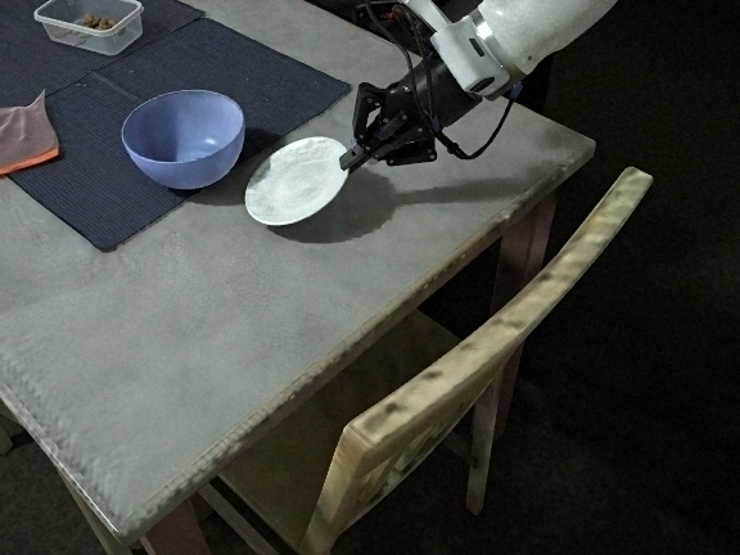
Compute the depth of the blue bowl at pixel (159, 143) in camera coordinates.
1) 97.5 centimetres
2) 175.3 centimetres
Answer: 1) 97.5 centimetres
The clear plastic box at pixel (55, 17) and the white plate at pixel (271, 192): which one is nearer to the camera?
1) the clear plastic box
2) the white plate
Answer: 2) the white plate
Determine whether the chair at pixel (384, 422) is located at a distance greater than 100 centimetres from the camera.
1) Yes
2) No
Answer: 2) No
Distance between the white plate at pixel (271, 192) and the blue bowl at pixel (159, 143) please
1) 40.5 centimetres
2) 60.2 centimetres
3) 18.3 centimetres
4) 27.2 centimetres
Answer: 3) 18.3 centimetres
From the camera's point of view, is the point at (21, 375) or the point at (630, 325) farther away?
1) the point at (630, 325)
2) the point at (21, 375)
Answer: 1) the point at (630, 325)
